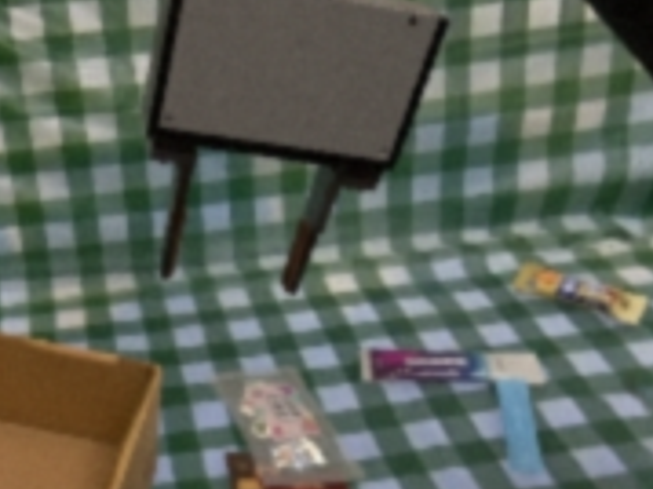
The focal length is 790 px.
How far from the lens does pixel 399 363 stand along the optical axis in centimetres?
74.1

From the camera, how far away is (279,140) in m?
0.443

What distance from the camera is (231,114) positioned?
42.9 centimetres

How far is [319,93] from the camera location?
17.20 inches

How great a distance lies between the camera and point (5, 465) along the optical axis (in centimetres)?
56.7

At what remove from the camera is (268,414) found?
25.56 inches

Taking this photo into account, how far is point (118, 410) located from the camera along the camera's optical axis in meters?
0.576

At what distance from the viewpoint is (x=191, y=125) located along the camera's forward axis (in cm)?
42.5

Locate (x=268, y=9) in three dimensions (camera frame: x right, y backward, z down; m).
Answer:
(-0.032, -0.409, -0.116)

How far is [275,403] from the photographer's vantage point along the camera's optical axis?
26.02 inches
